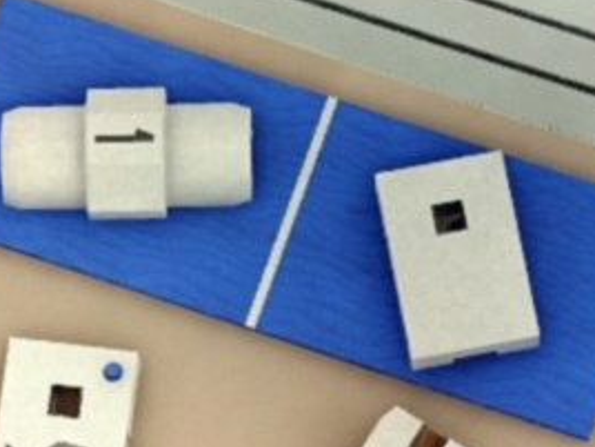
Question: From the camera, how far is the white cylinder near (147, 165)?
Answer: 8.8 ft.

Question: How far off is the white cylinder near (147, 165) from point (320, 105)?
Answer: 0.3 ft.

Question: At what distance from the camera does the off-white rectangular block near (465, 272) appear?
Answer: 8.8 ft.

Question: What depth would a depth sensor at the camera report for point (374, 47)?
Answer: 9.5 ft.

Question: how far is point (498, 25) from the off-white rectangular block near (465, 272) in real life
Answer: 0.8 ft.

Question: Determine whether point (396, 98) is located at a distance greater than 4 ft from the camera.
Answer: Yes.

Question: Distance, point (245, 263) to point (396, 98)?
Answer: 0.4 ft.

